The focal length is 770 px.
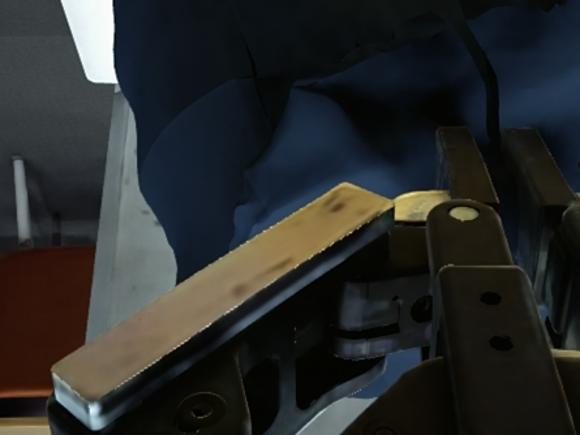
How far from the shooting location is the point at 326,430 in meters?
0.639

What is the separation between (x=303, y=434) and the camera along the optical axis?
638 millimetres

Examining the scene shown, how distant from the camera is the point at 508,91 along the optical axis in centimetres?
17.9

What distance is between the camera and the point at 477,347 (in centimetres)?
8.9

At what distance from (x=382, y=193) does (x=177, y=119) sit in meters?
0.099

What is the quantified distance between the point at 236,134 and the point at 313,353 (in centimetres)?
11.8

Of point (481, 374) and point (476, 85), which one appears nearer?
point (481, 374)

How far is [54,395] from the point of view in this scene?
0.090 meters

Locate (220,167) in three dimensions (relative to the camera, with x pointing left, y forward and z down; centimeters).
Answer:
(2.1, 23.4, -1.5)

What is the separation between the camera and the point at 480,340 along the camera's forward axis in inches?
3.54

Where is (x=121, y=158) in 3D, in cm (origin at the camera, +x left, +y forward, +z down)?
(16.3, 74.7, -5.8)

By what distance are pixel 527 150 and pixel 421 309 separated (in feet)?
0.150

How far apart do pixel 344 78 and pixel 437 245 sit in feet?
0.210

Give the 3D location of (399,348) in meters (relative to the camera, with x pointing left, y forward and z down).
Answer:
(-0.018, 0.127, 0.021)

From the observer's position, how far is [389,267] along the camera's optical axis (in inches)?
4.78

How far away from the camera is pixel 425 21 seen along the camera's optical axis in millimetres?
171

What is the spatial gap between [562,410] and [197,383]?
0.133 feet

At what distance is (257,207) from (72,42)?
1.861 m

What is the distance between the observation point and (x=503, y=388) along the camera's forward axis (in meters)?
0.083
